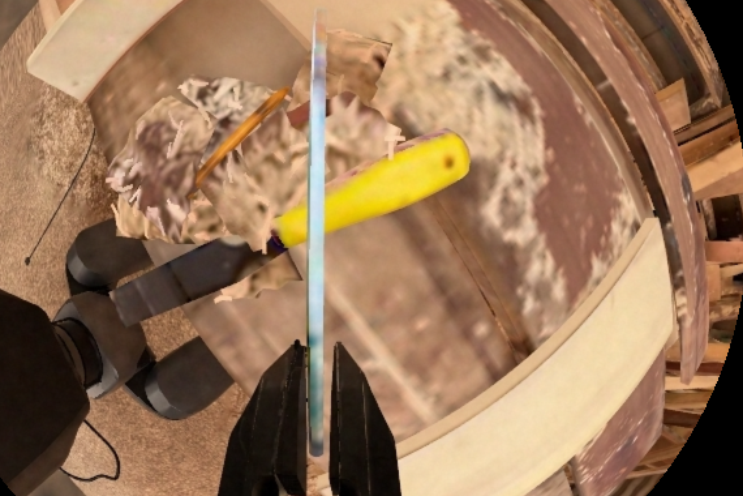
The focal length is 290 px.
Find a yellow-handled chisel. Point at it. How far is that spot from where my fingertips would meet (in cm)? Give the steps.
Where the fingertips would meet: at (317, 346), depth ~ 9.8 cm
Yellow-handled chisel: at (236, 257), depth ~ 16.3 cm
Ahead = object depth - fingertip depth = 16.3 - 9.8 = 6.5 cm
Right of the fingertips ~ -5.1 cm
Down from the fingertips ~ -2.4 cm
Straight-line distance = sqrt(ahead**2 + right**2 + down**2) = sqrt(6.5**2 + (-5.1)**2 + (-2.4)**2) = 8.6 cm
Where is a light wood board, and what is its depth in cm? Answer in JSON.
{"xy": [480, 453], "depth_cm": 15.0}
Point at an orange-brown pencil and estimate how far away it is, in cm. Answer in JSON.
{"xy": [274, 98], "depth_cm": 16.7}
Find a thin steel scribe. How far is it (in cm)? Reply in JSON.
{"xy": [320, 54], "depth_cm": 10.7}
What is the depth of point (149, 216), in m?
0.16
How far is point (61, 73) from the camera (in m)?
0.14
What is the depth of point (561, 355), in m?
0.15
